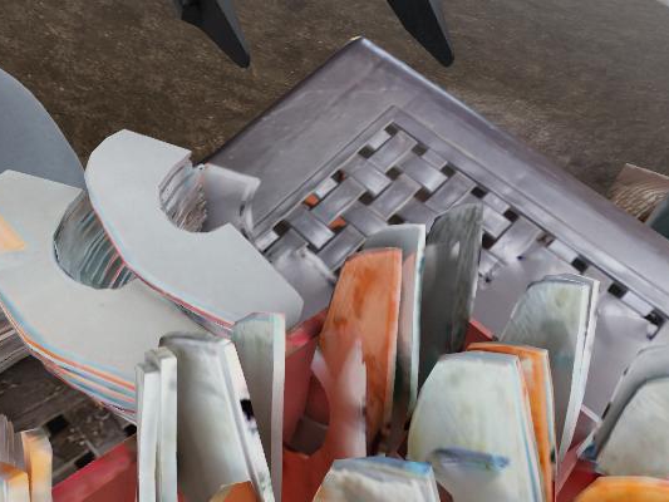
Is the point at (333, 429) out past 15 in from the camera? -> no
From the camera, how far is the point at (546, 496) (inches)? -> 8.8 in
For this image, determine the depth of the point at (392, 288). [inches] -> 8.8 in
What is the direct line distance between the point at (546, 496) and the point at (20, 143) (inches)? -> 26.5 in
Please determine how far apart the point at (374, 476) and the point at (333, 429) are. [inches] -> 4.0 in
